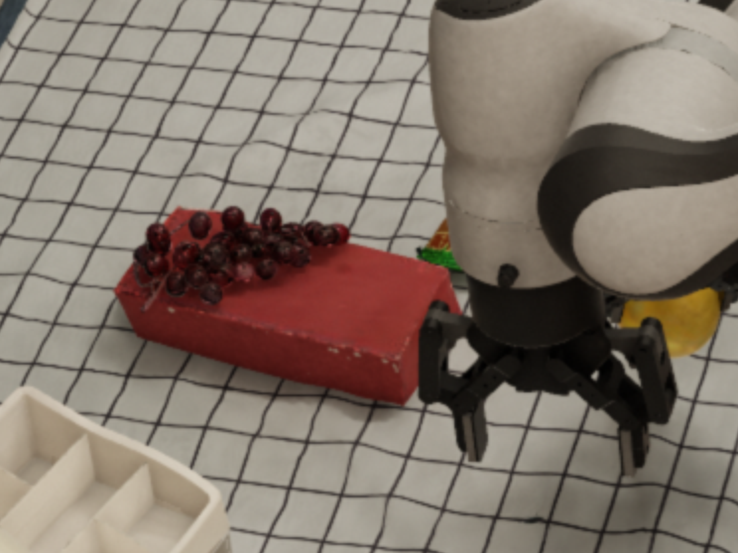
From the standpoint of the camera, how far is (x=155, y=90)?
2.82m

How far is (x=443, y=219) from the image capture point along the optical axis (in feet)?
8.71

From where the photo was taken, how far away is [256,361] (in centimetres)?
252.8

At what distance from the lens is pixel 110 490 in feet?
7.11

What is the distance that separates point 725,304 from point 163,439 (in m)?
0.42

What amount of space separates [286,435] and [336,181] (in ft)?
0.99

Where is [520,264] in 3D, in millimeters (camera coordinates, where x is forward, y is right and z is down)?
(1864, 82, -6)

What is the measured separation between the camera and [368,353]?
8.093 feet

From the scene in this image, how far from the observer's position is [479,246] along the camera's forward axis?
186.7 centimetres

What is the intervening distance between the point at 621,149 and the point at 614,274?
66 mm

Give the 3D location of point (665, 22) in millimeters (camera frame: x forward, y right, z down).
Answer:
(1796, 155, -132)

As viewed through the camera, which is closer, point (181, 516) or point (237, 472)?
point (181, 516)

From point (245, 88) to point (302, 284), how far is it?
1.072 feet

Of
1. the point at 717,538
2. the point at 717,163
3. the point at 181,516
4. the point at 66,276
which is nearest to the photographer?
the point at 717,163

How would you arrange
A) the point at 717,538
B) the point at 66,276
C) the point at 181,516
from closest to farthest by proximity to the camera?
the point at 181,516 → the point at 717,538 → the point at 66,276

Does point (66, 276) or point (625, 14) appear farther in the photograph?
point (66, 276)

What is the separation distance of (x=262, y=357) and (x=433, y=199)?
0.23 metres

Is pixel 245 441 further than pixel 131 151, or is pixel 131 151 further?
pixel 131 151

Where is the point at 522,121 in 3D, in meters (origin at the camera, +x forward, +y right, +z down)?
(1.806, 0.081, -0.081)

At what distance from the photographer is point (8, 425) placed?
2.16 metres

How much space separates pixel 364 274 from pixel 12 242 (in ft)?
1.01

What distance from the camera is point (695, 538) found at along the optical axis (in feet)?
7.74

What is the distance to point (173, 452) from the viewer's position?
2.48 metres
